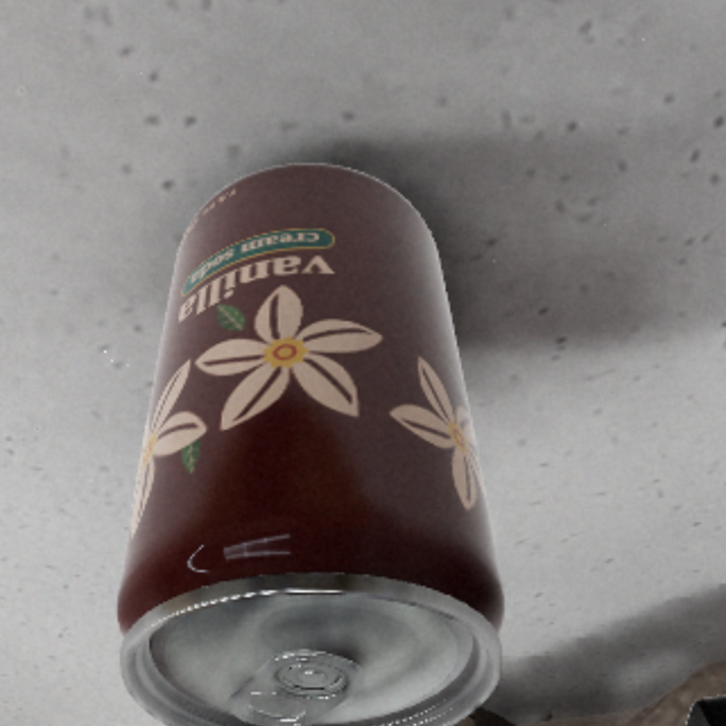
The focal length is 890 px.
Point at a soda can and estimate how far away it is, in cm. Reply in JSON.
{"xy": [304, 627], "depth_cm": 11.0}
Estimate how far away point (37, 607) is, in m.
0.29
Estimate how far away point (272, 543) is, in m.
0.10
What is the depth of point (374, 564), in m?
0.10
